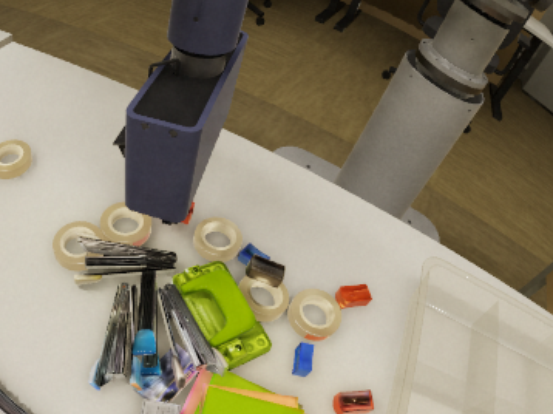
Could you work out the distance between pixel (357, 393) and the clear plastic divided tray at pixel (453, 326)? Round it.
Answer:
Approximately 6 inches.
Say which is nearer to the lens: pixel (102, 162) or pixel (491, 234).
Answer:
Pixel (102, 162).
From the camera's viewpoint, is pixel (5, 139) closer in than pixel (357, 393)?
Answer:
No.
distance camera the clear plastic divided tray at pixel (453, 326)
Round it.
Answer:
Approximately 17 inches.
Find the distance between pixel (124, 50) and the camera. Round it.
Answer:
Approximately 77 inches.
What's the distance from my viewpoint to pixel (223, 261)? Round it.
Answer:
Approximately 15 inches.
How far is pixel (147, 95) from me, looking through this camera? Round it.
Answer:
Approximately 9 inches.
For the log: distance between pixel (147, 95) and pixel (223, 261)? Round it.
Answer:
Approximately 8 inches.
